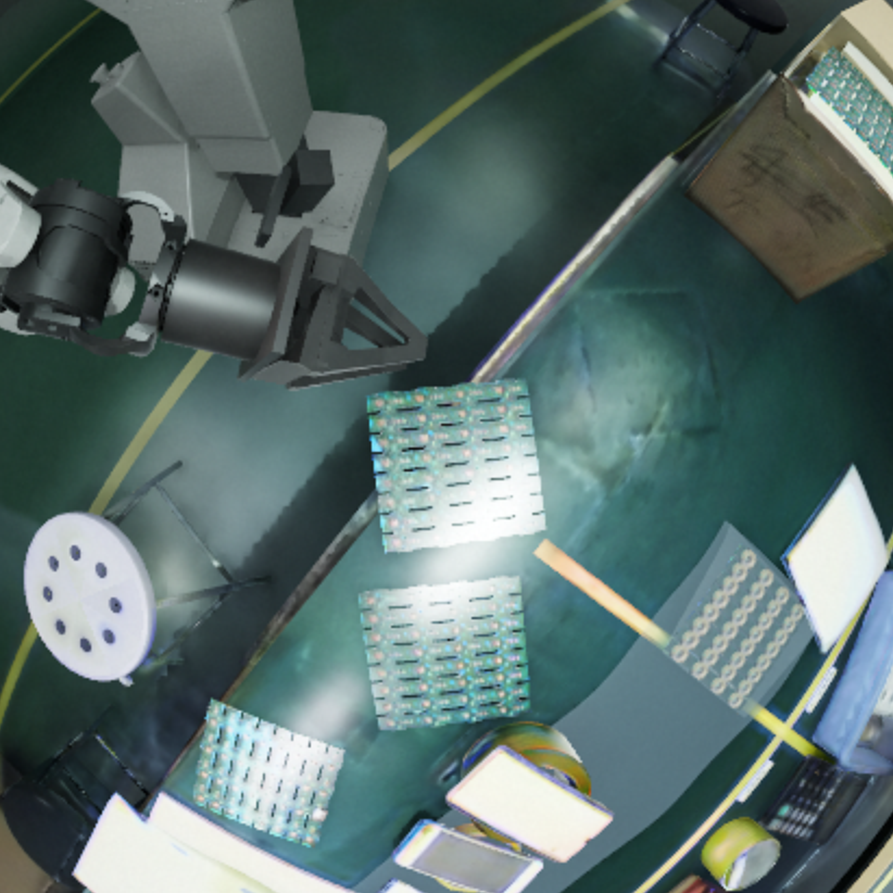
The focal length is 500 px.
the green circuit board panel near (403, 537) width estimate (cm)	11.6
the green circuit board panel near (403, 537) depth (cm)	40.2
